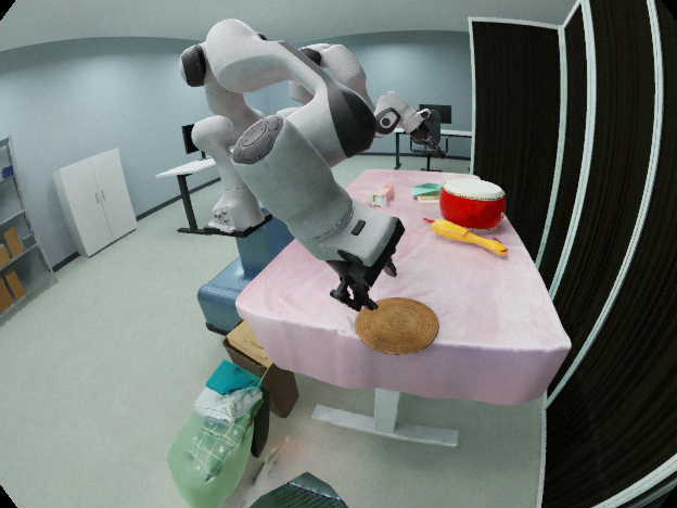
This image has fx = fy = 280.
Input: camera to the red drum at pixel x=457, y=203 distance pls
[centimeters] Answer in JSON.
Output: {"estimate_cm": 79.6}
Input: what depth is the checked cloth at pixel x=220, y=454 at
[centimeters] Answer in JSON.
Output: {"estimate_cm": 63.4}
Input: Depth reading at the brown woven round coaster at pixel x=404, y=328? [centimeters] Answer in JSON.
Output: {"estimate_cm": 48.4}
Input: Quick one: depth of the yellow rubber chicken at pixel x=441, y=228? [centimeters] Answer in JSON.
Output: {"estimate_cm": 78.0}
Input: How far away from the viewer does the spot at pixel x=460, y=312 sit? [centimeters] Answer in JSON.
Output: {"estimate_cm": 51.2}
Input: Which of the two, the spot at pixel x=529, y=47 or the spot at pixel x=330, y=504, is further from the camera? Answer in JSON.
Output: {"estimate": "spot at pixel x=529, y=47"}
